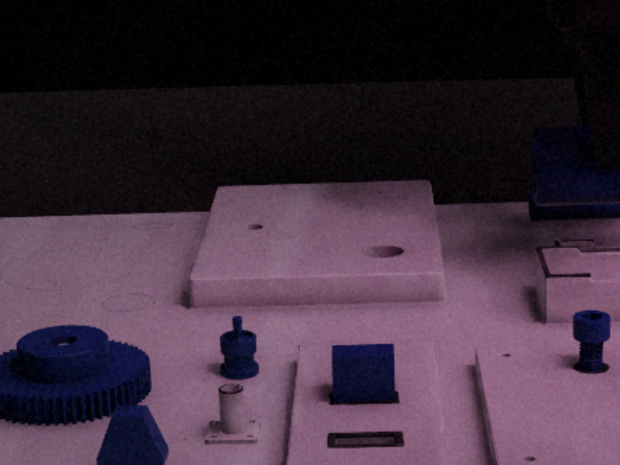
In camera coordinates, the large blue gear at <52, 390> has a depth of 58.2 centimetres.
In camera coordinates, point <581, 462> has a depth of 51.3 centimetres.
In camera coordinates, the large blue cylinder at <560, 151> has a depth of 71.0 centimetres.
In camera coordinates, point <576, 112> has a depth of 104.9 centimetres.
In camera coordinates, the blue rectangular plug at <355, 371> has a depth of 56.2 centimetres.
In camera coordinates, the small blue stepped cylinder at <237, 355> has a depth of 61.0 centimetres.
